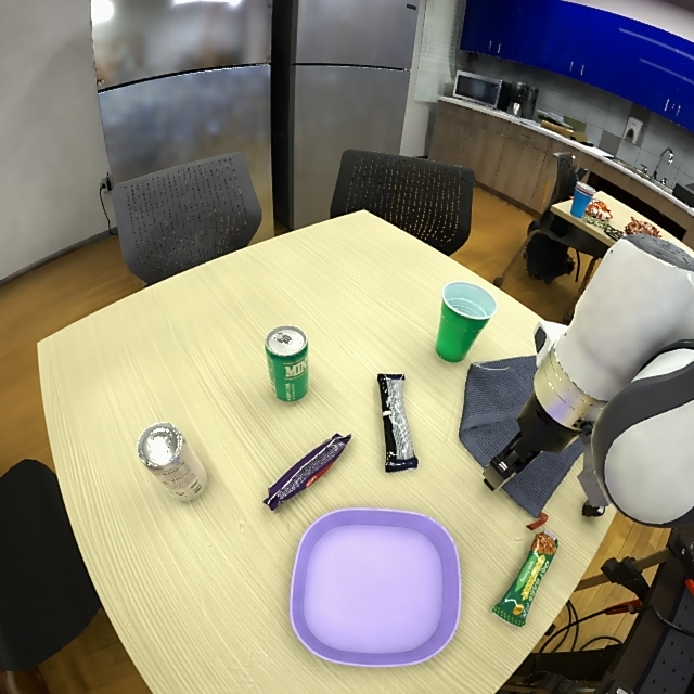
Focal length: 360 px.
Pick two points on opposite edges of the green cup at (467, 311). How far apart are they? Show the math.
True span ≈ 12.8 cm
Edge pixels: (462, 359), (471, 283)
Apparent span = √((471 − 462)² + (359 − 283)²) = 77 px
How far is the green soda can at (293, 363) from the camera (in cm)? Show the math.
True span ≈ 5.6 cm
Edge pixels: (266, 363), (309, 363)
Apparent span = 309 − 266 = 43 px
Distance from the camera = focal length × true span ÷ apparent span = 360 × 5.6 ÷ 43 = 46.9 cm
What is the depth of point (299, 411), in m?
0.505
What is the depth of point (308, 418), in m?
0.498
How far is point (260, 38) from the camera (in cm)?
120.1
